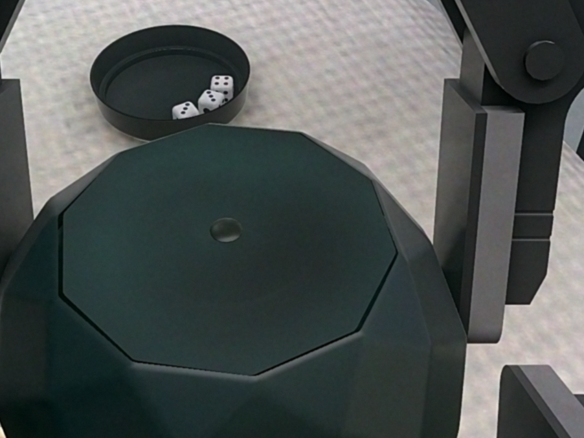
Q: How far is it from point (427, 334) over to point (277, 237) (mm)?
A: 23 mm
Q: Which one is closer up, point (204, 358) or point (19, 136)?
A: point (204, 358)
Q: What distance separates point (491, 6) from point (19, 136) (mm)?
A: 74 mm
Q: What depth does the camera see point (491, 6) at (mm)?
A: 110 mm
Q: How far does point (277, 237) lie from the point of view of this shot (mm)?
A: 115 mm
